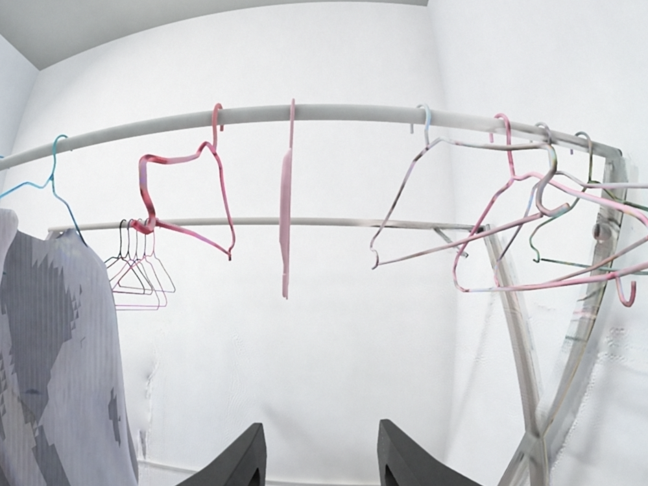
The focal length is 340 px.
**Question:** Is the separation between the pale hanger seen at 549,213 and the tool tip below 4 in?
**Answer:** no

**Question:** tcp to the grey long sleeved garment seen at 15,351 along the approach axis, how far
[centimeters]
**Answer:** 16.2 cm

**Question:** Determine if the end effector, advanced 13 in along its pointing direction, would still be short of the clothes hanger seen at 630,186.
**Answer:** no

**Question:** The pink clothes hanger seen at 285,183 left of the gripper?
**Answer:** yes

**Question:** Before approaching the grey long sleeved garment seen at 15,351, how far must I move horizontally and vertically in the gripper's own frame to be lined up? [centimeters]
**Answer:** 34.5 cm to the left, 8.2 cm down

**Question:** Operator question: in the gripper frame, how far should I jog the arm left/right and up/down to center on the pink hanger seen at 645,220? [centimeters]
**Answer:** 22.7 cm to the right, 7.2 cm up

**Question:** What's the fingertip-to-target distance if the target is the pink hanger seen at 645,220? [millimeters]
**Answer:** 252 mm

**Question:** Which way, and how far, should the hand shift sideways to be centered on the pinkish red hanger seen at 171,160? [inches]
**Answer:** 4.3 in to the left

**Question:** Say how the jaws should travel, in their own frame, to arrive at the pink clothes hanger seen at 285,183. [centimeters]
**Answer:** 1.5 cm to the left, 7.5 cm up, 7.4 cm forward

